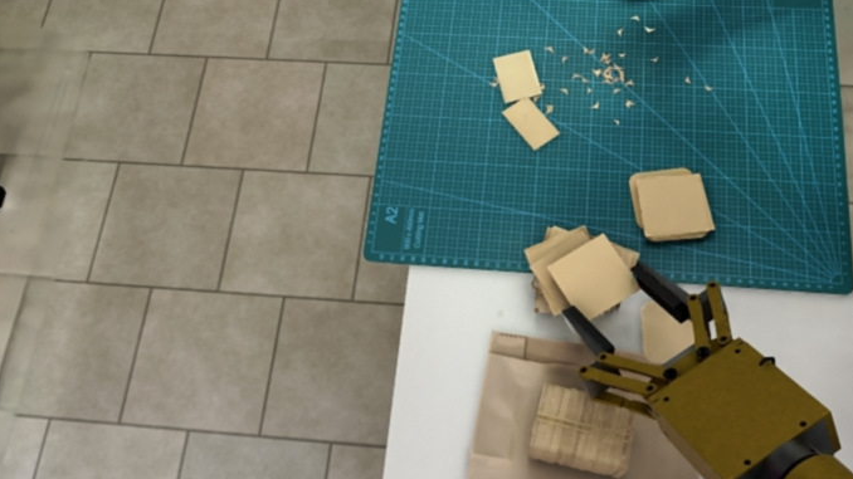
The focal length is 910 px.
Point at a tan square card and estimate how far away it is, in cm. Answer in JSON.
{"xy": [598, 278], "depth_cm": 78.4}
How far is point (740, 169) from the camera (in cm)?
87.3
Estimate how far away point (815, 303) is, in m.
0.818
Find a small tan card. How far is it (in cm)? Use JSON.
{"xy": [540, 128], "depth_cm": 90.3}
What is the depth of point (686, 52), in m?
0.929
